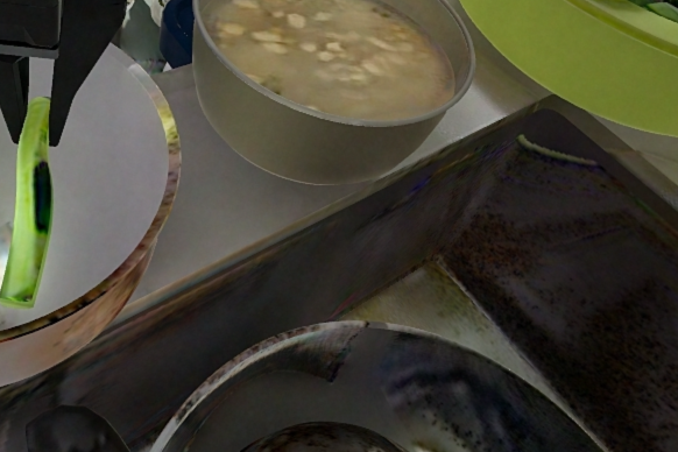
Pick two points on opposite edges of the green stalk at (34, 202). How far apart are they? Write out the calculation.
Physical span ≈ 1.2 cm
Endpoints: (16, 200), (53, 205)
Span in pixels = √((53 - 16)² + (205 - 200)²) = 37 px
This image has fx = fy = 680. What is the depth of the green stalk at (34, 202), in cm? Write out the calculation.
Distance from the camera = focal length · physical span / span in pixels = 680 · 1.2 / 37 = 22.1 cm
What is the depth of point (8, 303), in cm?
20.8
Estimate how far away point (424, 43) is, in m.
0.373
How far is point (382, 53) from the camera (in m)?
0.359
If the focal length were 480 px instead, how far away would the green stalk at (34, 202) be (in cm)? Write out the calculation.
Distance from the camera = focal length · physical span / span in pixels = 480 · 1.2 / 37 = 15.6 cm
